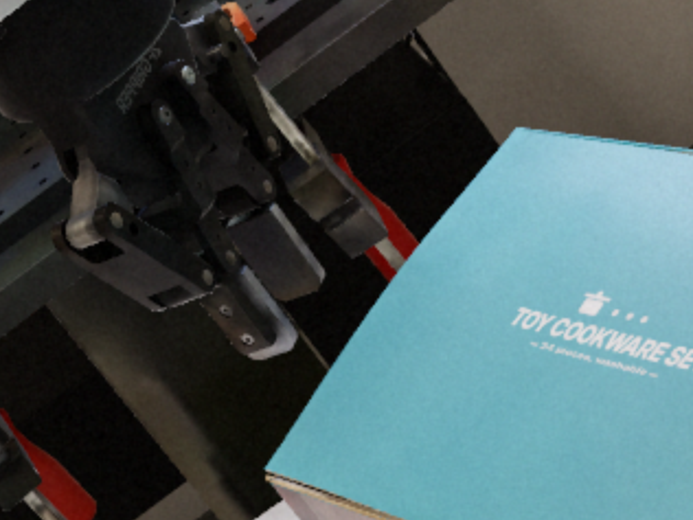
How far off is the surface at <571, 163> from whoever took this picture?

~897 mm.

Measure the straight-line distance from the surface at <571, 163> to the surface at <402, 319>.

~76 mm.

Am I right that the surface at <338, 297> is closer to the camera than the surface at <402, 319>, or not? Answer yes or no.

No.

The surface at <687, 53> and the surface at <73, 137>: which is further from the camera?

The surface at <687, 53>.

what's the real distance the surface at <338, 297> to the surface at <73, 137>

~960 mm.

